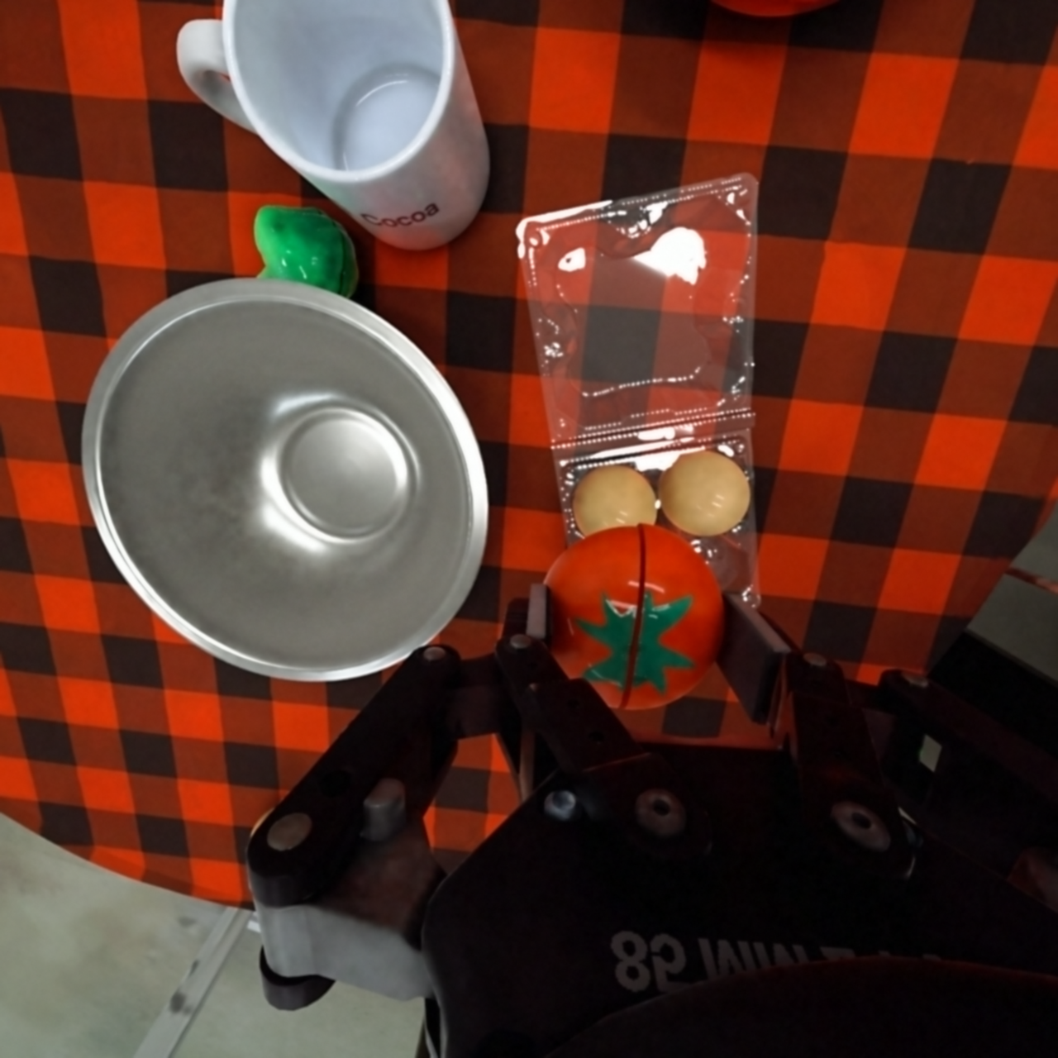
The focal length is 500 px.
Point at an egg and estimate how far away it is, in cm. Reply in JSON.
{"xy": [697, 477], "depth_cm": 24.9}
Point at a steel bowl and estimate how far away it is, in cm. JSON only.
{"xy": [248, 407], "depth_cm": 29.3}
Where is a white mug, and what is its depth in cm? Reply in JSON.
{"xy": [354, 80], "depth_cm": 24.5}
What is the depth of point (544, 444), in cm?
30.5
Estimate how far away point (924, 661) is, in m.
0.332
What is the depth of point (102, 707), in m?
0.378
